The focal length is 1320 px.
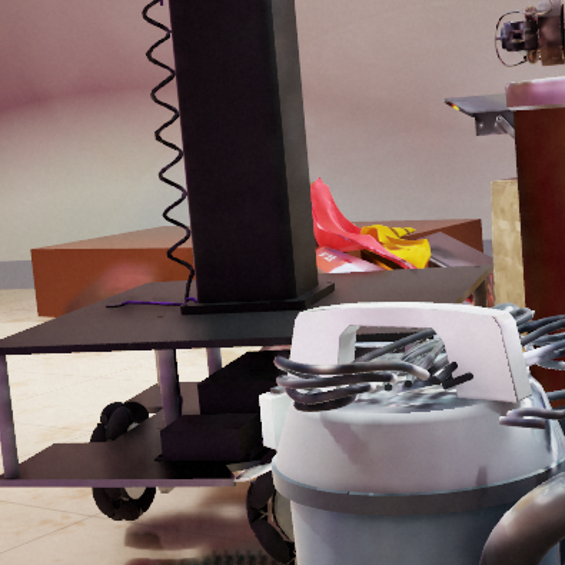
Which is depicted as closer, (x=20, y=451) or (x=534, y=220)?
(x=534, y=220)

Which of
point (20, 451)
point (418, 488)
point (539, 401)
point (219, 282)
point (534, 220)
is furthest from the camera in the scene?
point (20, 451)

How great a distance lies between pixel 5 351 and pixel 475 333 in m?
0.730

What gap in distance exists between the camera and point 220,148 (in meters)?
1.740

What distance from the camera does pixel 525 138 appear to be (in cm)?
165.8

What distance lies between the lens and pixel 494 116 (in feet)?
8.505

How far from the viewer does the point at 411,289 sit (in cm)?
182.4

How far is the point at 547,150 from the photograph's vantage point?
1.614 meters

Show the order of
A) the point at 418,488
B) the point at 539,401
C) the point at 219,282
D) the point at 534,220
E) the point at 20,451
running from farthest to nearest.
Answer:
the point at 20,451, the point at 219,282, the point at 534,220, the point at 539,401, the point at 418,488

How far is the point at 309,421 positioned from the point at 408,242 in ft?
6.207

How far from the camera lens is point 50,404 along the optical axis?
2873 millimetres

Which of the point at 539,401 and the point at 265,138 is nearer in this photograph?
the point at 539,401

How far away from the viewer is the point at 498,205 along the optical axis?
260.0cm

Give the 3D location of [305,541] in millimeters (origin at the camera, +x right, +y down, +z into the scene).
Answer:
(20, 227, 1157)

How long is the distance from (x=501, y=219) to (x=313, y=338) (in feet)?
4.781

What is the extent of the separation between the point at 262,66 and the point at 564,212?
16.83 inches

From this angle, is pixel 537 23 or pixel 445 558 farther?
pixel 537 23

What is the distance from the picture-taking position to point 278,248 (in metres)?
1.738

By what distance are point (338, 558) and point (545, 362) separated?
24.8cm

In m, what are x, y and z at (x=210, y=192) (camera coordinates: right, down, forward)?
(-0.095, -0.119, 1.753)

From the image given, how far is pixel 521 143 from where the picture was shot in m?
1.676

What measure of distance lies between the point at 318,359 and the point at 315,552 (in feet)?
0.580

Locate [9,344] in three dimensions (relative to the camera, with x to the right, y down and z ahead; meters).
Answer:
(-0.342, 0.077, 1.657)
